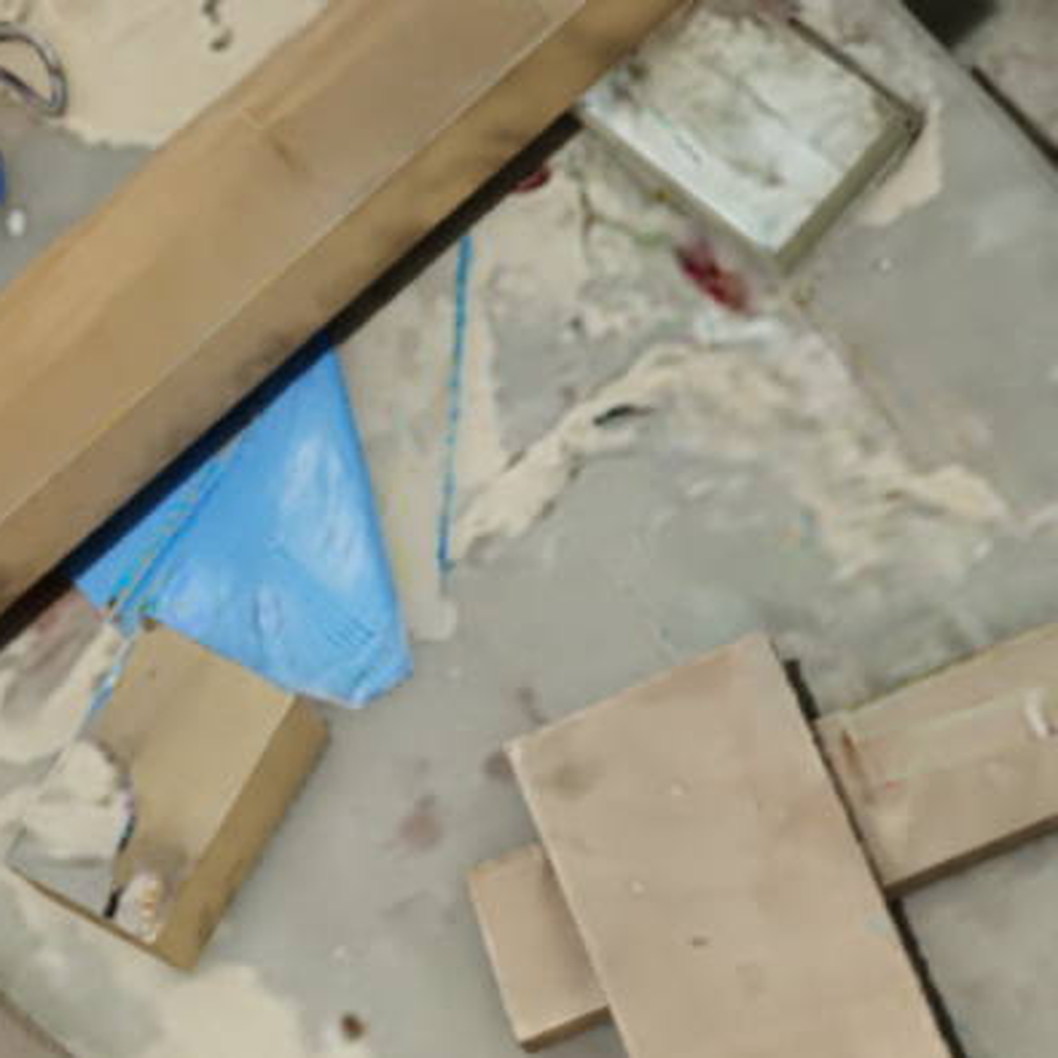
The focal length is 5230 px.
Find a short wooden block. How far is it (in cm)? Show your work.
Location: (157, 796)
Opposite edges: (91, 923), (241, 665)
Size in the image = sqrt((241 - 91)^2 + (923 - 665)^2) = 298 px
Physical size: about 8.1 cm
Distance = focal length * physical size / size in the image = 5230 * 8.1 / 298 = 142.2 cm
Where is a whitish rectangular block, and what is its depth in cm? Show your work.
Location: (731, 79)
Opposite edges: (645, 40), (850, 201)
Size in the image = sqrt((850 - 645)^2 + (201 - 40)^2) = 261 px
Physical size: about 7.5 cm
Distance = focal length * physical size / size in the image = 5230 * 7.5 / 261 = 150.3 cm
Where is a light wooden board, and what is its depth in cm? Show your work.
Location: (640, 890)
Opposite edges: (529, 845), (1025, 845)
Size in the image = 1025 - 529 = 496 px
Physical size: about 13.1 cm
Distance = focal length * physical size / size in the image = 5230 * 13.1 / 496 = 138.1 cm
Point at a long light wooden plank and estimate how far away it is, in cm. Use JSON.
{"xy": [355, 114], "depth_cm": 144.1}
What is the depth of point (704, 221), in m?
1.47
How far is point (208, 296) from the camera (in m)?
1.43
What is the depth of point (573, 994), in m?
1.39
